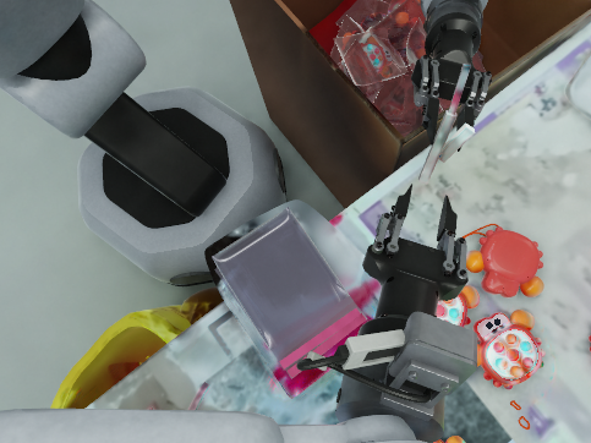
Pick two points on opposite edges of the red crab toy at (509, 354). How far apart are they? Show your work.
True size ≈ 9.8 cm
Edges: (495, 312), (519, 384)
Size in pixels = sqrt((519 - 495)^2 + (384 - 312)^2) = 76 px
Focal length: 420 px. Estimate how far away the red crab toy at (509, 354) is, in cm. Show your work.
Distance from the camera = focal length * true size / size in pixels = 420 * 9.8 / 76 = 54.2 cm
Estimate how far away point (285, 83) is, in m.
0.991
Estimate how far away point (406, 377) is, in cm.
25.1
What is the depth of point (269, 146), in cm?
122.5
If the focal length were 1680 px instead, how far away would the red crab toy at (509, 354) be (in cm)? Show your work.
Distance from the camera = focal length * true size / size in pixels = 1680 * 9.8 / 76 = 216.6 cm
